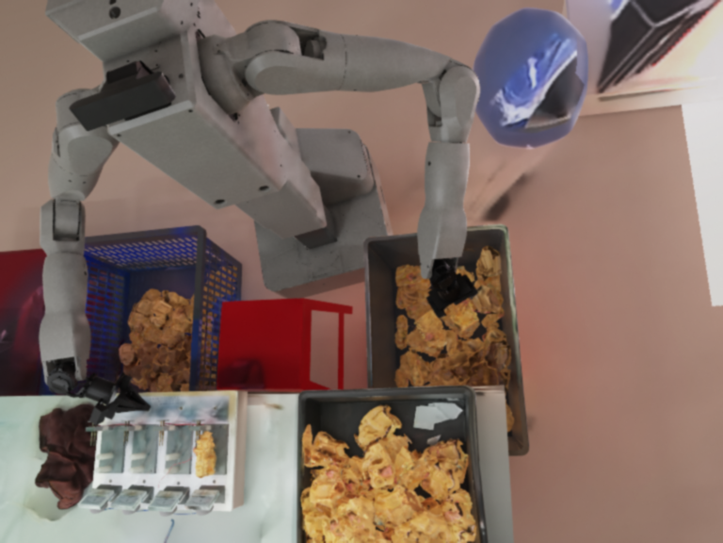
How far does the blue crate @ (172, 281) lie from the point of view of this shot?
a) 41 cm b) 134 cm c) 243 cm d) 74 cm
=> c
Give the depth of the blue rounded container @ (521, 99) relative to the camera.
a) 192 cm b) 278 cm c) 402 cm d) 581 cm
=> a
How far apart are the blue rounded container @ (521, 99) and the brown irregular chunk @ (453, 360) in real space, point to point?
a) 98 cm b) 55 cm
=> a
